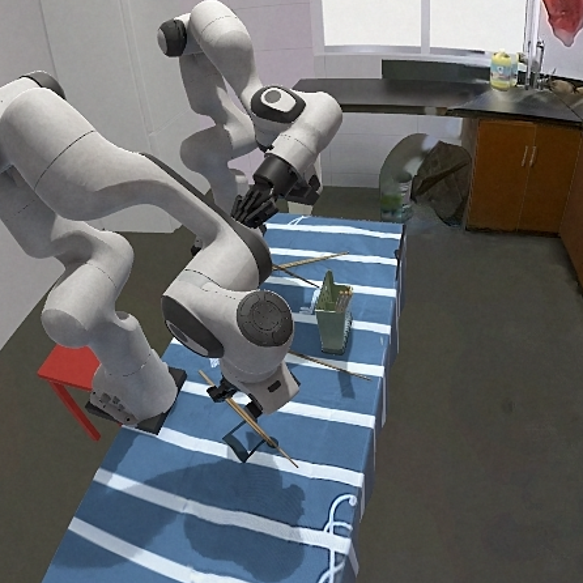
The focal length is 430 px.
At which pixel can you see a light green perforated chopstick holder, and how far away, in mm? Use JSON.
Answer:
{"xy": [324, 318], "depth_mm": 940}

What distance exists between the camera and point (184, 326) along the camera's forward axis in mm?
524

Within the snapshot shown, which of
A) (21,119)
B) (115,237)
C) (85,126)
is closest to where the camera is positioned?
(21,119)

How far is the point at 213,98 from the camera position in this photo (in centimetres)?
106.5

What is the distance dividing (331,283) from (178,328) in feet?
1.893

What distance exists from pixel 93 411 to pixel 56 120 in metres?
0.715

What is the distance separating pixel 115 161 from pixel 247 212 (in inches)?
12.51

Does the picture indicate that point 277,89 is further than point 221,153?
No

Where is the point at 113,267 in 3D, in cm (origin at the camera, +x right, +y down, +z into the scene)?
(-31.8, -4.0, 72.8)

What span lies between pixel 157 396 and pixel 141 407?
4.2 cm

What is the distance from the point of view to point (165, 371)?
93.9 cm

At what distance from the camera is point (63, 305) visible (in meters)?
0.629

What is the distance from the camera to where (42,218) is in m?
0.599

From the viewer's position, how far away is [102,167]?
18.21 inches

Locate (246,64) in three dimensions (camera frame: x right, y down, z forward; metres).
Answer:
(-0.106, -0.502, 0.871)

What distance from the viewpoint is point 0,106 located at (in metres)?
0.451

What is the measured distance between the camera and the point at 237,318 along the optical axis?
1.616ft

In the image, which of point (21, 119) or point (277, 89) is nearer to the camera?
point (21, 119)
